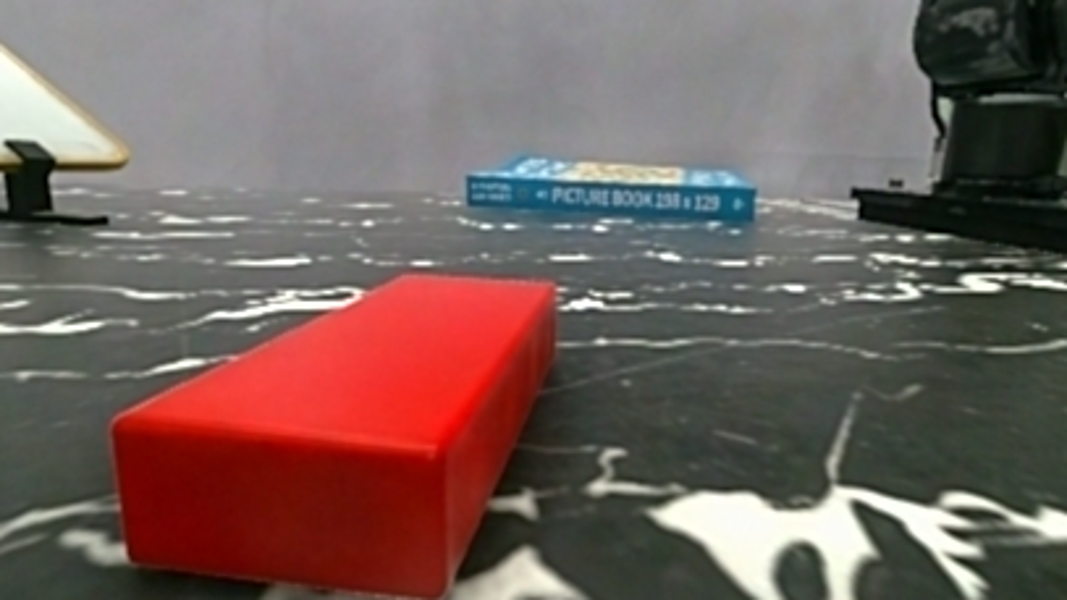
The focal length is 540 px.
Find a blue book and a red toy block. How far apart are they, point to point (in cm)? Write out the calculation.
Blue book: at (507, 189), depth ≈ 37.9 cm
Red toy block: at (436, 386), depth ≈ 5.3 cm
Difference in the image plane ≈ 6.9 cm
Depth difference = 37.9 − 5.3 = 32.6 cm
Total distance = √(difference in the image plane² + depth difference²) = √(6.9² + 32.6²) = 33.3 cm
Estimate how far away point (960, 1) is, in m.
0.32
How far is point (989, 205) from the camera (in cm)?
31.9
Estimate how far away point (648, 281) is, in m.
0.17
